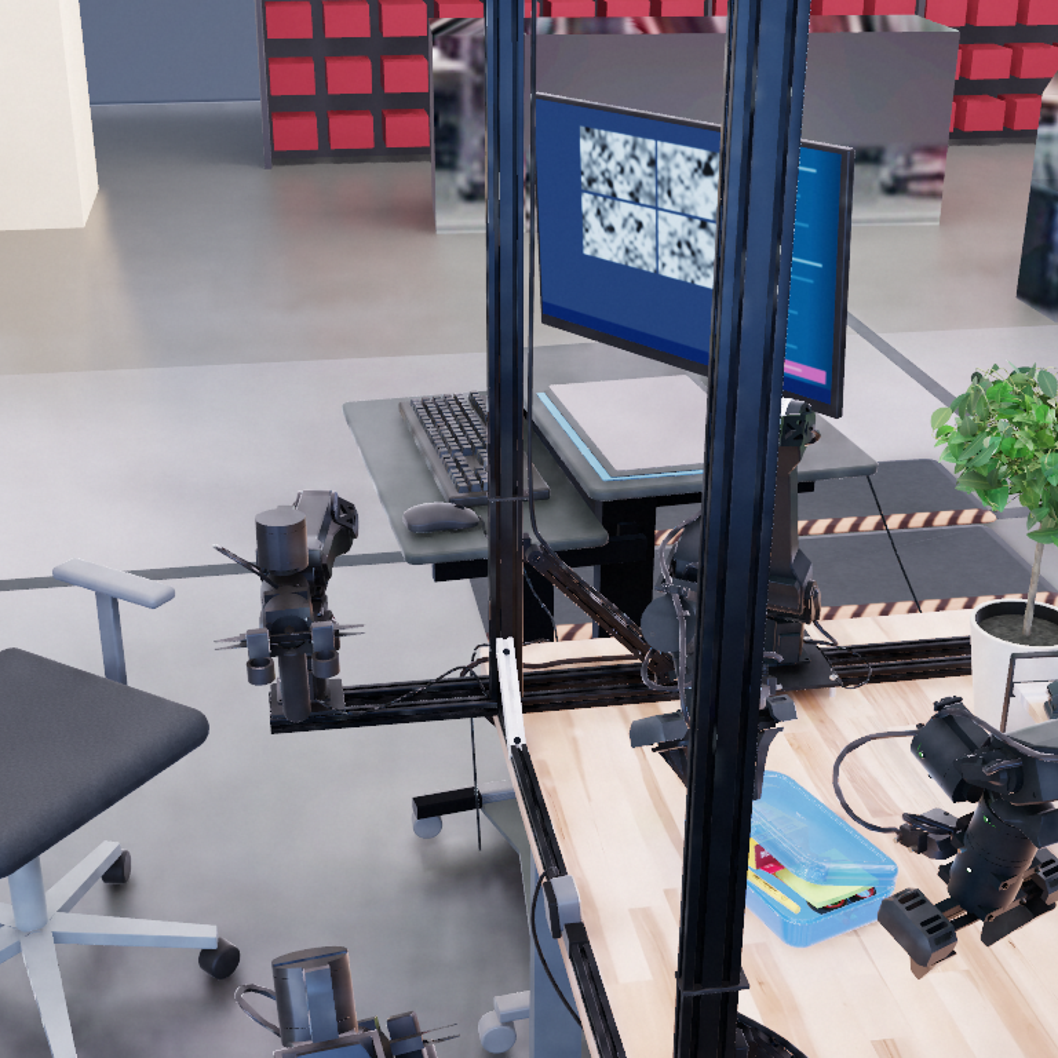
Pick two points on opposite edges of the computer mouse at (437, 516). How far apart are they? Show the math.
True span ≈ 10.9 cm
Edge pixels: (403, 520), (475, 513)
Span in pixels = √((475 - 403)² + (520 - 513)²) = 72 px
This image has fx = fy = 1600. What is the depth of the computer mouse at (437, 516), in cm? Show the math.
Depth = focal length · true span / span in pixels = 1600 · 10.9 / 72 = 242.2 cm
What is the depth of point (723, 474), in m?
0.94
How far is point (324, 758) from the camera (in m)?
3.44
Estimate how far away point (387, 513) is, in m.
2.42
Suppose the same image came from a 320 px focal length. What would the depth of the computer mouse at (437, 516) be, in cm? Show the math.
Depth = focal length · true span / span in pixels = 320 · 10.9 / 72 = 48.4 cm
